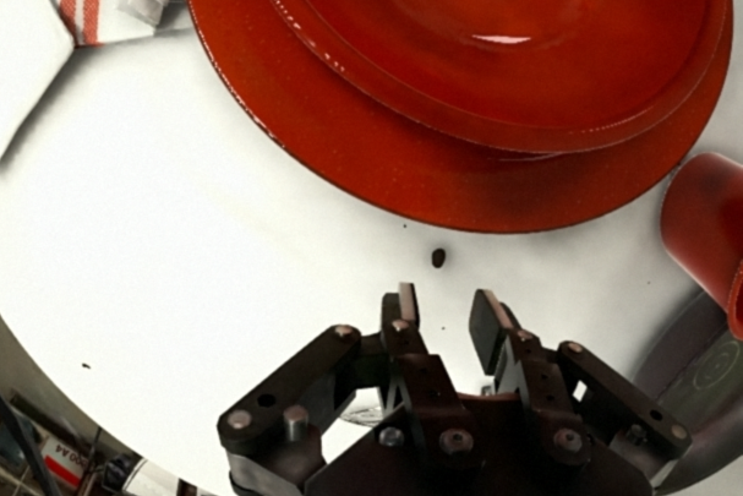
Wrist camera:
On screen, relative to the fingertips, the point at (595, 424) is lower.
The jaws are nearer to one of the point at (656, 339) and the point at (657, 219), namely the point at (657, 219).
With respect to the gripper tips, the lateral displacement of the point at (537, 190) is 4.4 cm to the right.
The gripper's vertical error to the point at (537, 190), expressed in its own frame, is 5.3 cm up.
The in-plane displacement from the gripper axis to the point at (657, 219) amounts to 15.1 cm to the right and 4.1 cm up.
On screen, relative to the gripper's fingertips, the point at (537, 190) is higher.
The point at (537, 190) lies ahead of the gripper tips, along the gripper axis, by 1.4 cm.
